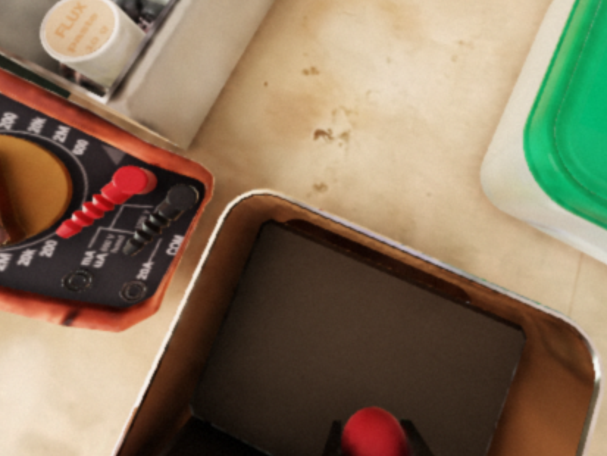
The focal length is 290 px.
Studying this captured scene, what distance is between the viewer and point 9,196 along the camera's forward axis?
0.387 ft

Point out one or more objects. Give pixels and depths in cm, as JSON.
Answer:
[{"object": "black banana plug", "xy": [172, 206], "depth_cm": 12.2}, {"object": "green lidded tub", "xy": [534, 209], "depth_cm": 12.3}, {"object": "small red ball", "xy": [362, 447], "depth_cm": 6.8}]

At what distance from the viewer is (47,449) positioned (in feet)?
0.62

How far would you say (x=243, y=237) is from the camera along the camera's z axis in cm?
12.5

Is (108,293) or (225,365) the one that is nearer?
(225,365)

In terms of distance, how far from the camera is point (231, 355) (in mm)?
119

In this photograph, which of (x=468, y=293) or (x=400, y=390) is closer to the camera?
(x=400, y=390)

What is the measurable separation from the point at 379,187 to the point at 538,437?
0.400ft

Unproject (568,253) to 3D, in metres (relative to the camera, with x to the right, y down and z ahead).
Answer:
(0.157, 0.014, 0.154)

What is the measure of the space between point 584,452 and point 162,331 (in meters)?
0.18

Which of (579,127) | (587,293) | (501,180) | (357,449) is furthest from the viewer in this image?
(587,293)

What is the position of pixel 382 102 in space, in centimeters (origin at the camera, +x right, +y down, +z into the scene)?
(5.4, -8.4, 17.2)

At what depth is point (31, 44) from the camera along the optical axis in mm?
166

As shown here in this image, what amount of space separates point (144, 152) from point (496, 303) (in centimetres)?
17.0

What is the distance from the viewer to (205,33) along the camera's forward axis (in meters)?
0.15

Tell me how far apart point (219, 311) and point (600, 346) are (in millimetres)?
202

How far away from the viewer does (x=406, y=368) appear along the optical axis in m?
0.11

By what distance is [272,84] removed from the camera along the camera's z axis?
0.598 ft
